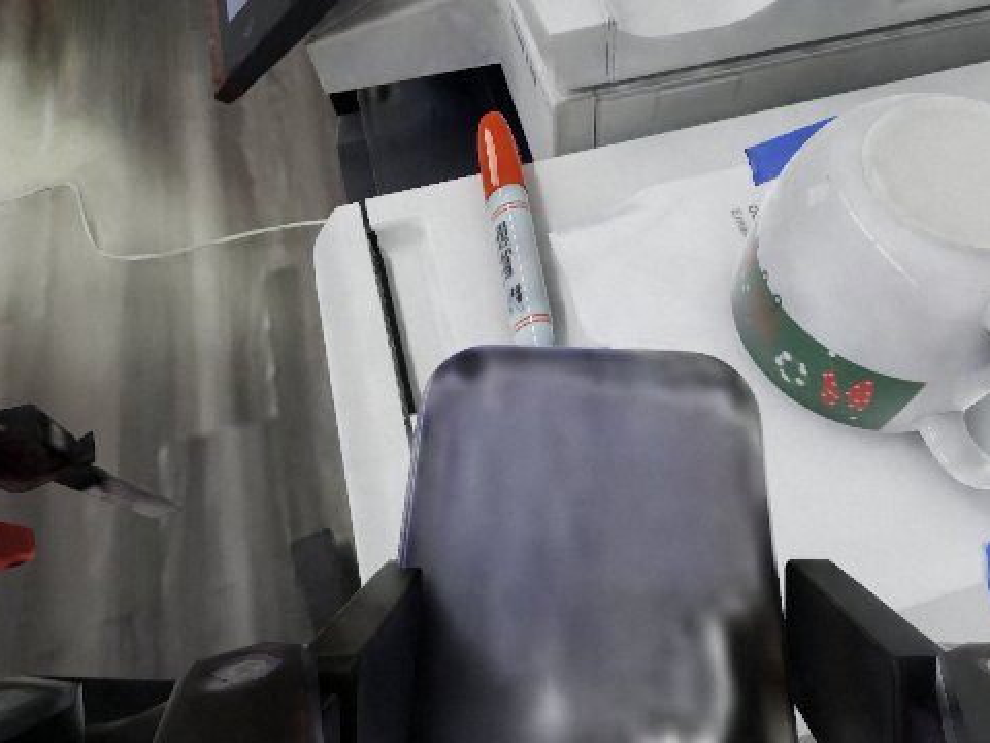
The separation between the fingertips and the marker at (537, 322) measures 178 mm.
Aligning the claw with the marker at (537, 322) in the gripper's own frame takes 23 mm to the left and 55 mm up.
